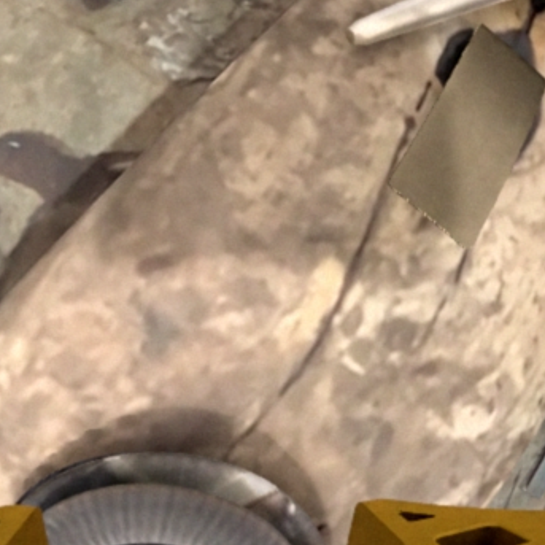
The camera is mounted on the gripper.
Prompt: Could you estimate how far the flat rectangular sheet near (x=472, y=99) is from the camera? Report lengths in m. A rough figure will do. Leave out the unit.
Response: 0.18

Prompt: i need the depth for the surface at (x=235, y=385)
Report lengths in m. A rough figure will do. Leave out the unit.
Response: 0.16

Prompt: Tell me which of the surface at (x=121, y=226) and the surface at (x=183, y=104) sits nearer to the lens.
Response: surface at (x=121, y=226)

Prompt: Compare the depth of the surface at (x=113, y=140) and the surface at (x=429, y=118). Which is farther?
Response: surface at (x=113, y=140)

Prompt: How far off is the surface at (x=425, y=32) from whoever took this picture? Report lengths in m. A rough figure will do. Leave out the unit.
Response: 0.18

Prompt: At what distance from the camera does the surface at (x=289, y=487) appear? Report lengths in m. A rough figure will do. Leave out the unit.
Response: 0.16

